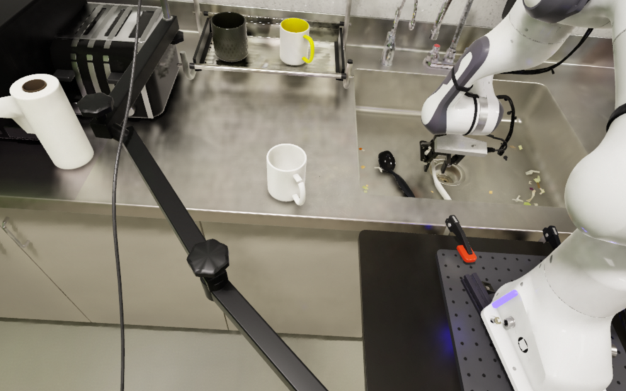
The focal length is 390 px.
Relative to the camera, the spot at (184, 228) sits at a depth of 387 mm.
The 3D distance between the dark cup @ (226, 30) and the paper towel roll @ (47, 97) comes to 482 mm.
The dish drainer @ (259, 45) sits 1193 mm from the camera.
Of the white mug @ (287, 159) and the spot at (506, 307), the more remote from the camera is the white mug @ (287, 159).
The spot at (379, 201) sits 885 mm from the camera.
